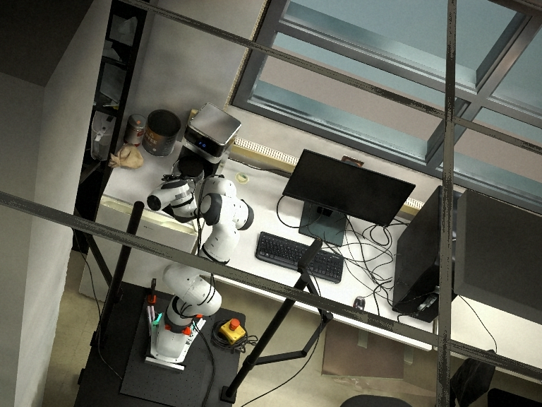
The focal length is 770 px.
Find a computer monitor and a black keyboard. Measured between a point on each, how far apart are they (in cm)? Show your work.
Computer monitor: pixel (376, 205), depth ≈ 380.9 cm
Black keyboard: pixel (278, 254), depth ≈ 381.4 cm
Difference across the image ≈ 53.9 cm
Depth difference = 381.4 - 380.9 = 0.5 cm
Total distance = √(difference across the image² + depth difference²) = √(53.9² + 0.5²) = 53.9 cm
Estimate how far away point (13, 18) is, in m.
1.543
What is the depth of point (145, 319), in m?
3.234
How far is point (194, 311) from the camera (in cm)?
293.4
